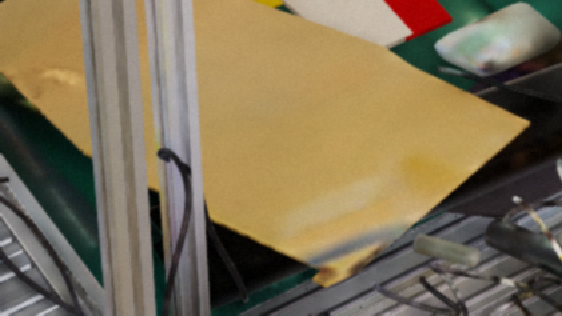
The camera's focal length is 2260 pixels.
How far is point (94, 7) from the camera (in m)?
1.546
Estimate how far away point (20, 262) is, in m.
2.199
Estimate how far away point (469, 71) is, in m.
2.458
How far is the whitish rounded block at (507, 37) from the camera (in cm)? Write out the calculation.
True size ≈ 11.5 cm
Endpoints: (451, 63), (546, 20)
Size in pixels = √((546 - 451)² + (63 - 20)²) = 104 px
Depth = focal length · true size / size in pixels = 2260 · 11.5 / 104 = 249.9 cm
